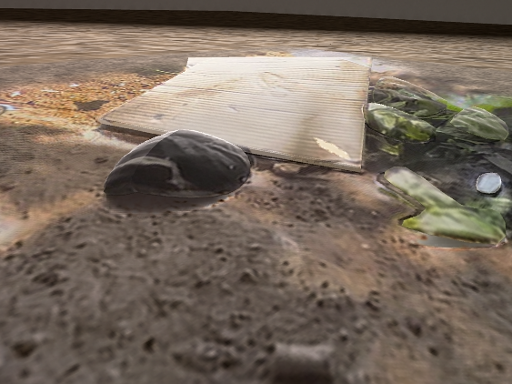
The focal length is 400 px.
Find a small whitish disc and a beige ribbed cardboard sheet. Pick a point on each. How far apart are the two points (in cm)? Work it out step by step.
Small whitish disc: at (487, 184), depth ≈ 32.4 cm
Beige ribbed cardboard sheet: at (271, 118), depth ≈ 47.2 cm
Difference in the image plane ≈ 18.1 cm
Depth difference = 47.2 − 32.4 = 14.8 cm
Straight-line distance = √(difference in the image plane² + depth difference²) = √(18.1² + 14.8²) = 23.4 cm
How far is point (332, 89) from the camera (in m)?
0.585
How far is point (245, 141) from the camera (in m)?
0.393
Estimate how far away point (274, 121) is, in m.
0.462
